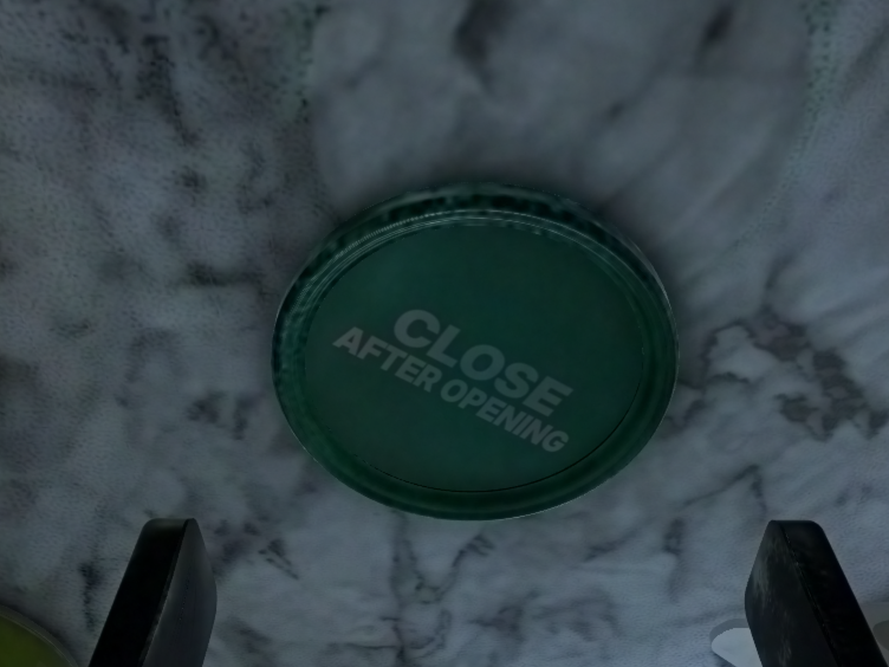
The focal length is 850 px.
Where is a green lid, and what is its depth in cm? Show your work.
Pixel: (531, 349)
Opposite edges: (270, 351), (679, 351)
Size in the image = 679 - 270 = 409 px
True size ≈ 8.6 cm
Distance from the camera = focal length · true size / size in the image = 850 · 8.6 / 409 = 17.9 cm
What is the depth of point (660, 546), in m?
0.23
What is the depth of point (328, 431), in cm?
19.6
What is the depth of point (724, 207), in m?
0.17
